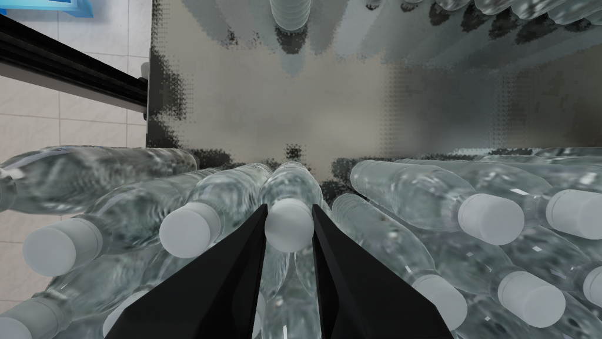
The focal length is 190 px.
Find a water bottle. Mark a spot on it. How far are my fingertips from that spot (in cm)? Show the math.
Where the fingertips would meet: pixel (289, 212), depth ~ 11.7 cm
Water bottle: pixel (410, 186), depth ~ 15.7 cm
Ahead = object depth - fingertip depth = 15.7 - 11.7 = 4.0 cm
Right of the fingertips ~ 9.8 cm
Down from the fingertips ~ -1.2 cm
Total distance = sqrt(ahead**2 + right**2 + down**2) = sqrt(4.0**2 + 9.8**2 + (-1.2)**2) = 10.7 cm
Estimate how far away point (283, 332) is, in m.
0.143
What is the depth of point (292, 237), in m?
0.105
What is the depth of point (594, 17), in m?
0.297
